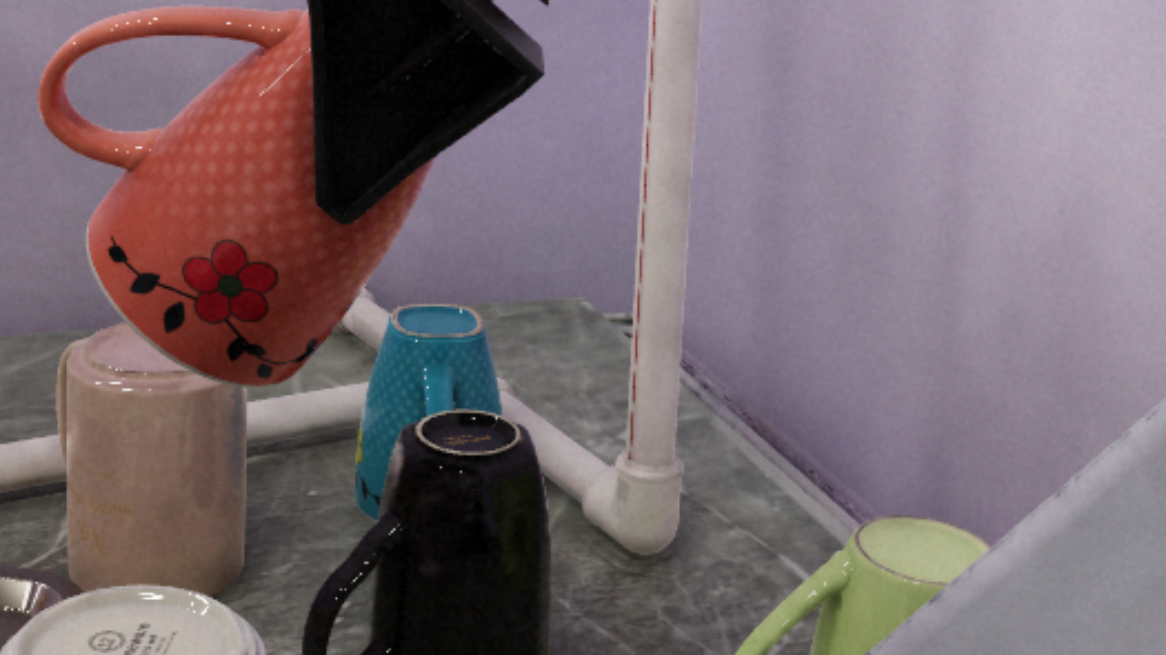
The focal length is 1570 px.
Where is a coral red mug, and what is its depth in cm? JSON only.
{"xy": [189, 283], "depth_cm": 45.1}
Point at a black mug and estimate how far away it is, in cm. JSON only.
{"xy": [454, 576], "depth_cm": 66.2}
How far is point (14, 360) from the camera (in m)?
1.035
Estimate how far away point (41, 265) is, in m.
1.079
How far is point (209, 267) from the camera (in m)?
0.449
